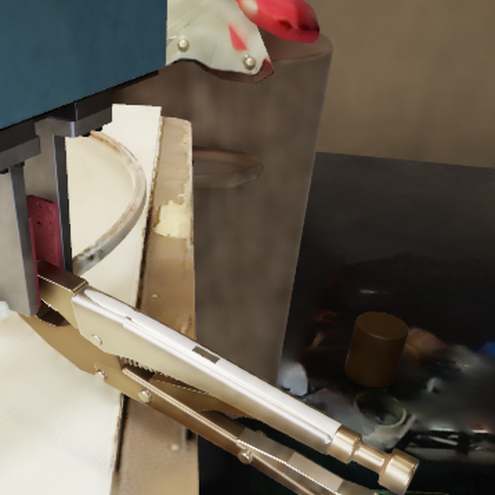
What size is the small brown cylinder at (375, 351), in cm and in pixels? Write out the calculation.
True span ≈ 13.1 cm
Edges: (367, 386), (385, 313)
Span in the image = sqrt((385 - 367)^2 + (386 - 313)^2) = 75 px
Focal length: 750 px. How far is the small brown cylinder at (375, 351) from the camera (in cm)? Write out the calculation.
Distance = focal length * true span / span in the image = 750 * 13.1 / 75 = 131.0 cm
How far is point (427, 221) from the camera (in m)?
1.896
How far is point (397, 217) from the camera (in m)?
1.909
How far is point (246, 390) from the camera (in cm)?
26.1
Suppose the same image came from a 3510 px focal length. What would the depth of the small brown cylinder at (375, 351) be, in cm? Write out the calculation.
Distance = focal length * true span / span in the image = 3510 * 13.1 / 75 = 613.1 cm
